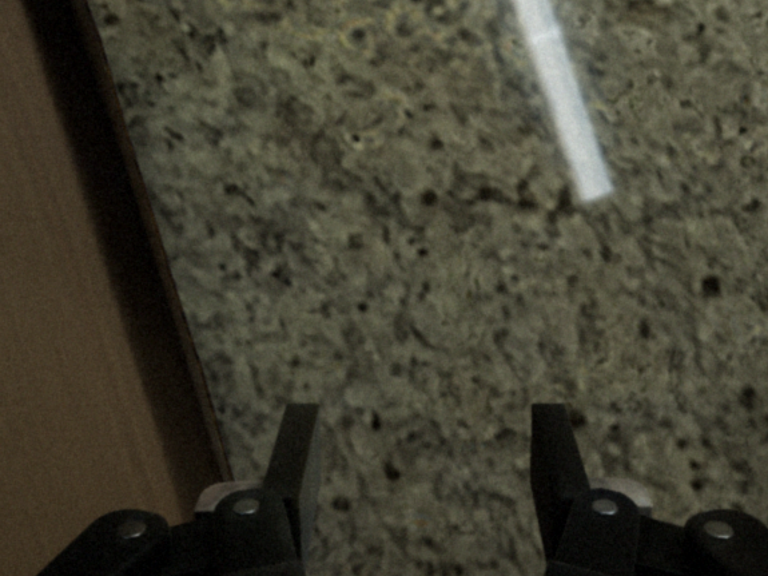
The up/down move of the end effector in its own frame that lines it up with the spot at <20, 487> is 0.091 m down.
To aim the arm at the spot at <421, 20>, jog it 0.002 m left and 0.080 m up.
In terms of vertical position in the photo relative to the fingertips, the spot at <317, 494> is further down.
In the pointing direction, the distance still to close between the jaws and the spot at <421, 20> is 0.209 m.
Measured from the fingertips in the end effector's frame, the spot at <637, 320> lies 0.096 m right, 0.047 m down and 0.181 m forward.
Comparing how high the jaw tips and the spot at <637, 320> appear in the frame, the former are lower.
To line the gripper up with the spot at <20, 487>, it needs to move 0.162 m left.
